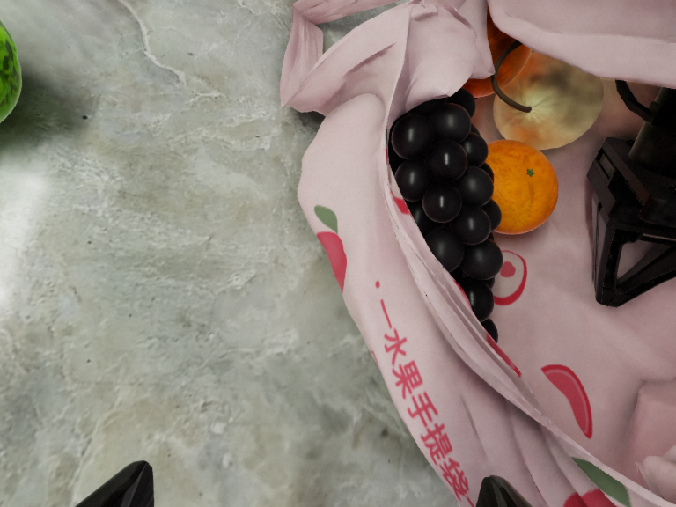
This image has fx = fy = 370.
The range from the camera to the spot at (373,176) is 7.0 inches.
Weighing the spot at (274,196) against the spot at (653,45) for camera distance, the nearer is the spot at (653,45).
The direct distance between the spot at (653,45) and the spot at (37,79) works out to 11.1 inches.
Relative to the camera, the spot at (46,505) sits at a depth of 6.2 inches.
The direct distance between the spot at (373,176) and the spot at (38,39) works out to 7.5 inches.
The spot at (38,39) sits 7.6 inches from the camera.
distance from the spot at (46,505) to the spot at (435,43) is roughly 10.5 inches
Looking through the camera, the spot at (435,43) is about 6.8 inches away.
